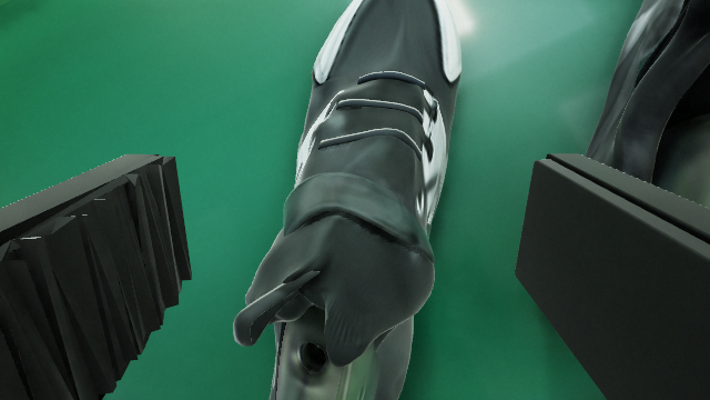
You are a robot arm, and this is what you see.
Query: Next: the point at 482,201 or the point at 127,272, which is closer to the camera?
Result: The point at 127,272
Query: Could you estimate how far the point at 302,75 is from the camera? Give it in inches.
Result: About 9.6 in
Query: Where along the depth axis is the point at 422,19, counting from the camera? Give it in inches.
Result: About 7.4 in
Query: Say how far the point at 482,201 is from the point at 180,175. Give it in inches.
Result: About 7.4 in
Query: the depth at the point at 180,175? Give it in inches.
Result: About 9.8 in
